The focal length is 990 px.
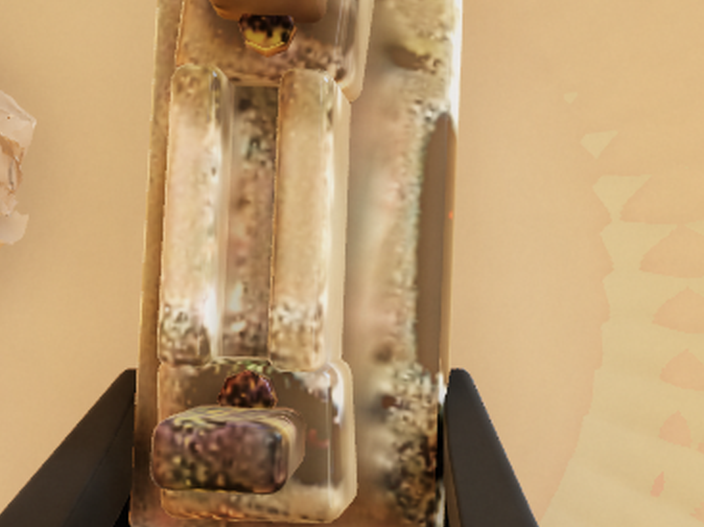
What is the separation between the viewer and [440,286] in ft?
0.379

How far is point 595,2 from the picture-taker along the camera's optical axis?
0.490ft

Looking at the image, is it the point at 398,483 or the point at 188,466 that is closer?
the point at 188,466

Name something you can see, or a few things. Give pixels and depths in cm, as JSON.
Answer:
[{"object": "fuse carrier", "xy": [282, 167], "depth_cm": 10.2}]

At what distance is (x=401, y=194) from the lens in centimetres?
11.6

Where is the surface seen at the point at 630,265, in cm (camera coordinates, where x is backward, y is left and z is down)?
(-14.9, -4.2, 0.0)

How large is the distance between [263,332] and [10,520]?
31 mm

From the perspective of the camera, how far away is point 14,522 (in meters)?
0.096

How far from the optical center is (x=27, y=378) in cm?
16.0

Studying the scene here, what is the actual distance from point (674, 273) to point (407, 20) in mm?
59

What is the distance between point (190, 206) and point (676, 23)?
8.2 cm

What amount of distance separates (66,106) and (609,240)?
0.090 metres

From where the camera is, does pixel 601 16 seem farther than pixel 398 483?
Yes

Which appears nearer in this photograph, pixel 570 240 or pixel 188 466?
pixel 188 466

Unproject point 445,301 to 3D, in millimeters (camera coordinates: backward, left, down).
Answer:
(-116, -11, 5)

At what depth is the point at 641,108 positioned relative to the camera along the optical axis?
0.148 m

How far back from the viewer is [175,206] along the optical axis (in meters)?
0.102

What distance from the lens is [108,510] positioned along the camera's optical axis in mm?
108
